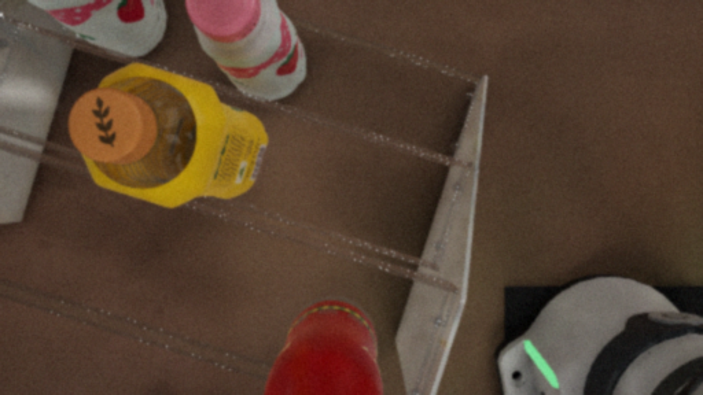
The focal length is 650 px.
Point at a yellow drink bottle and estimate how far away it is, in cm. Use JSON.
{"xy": [229, 158], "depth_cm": 36.6}
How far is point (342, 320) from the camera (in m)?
0.320
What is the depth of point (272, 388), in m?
0.252
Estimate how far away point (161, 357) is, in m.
0.567
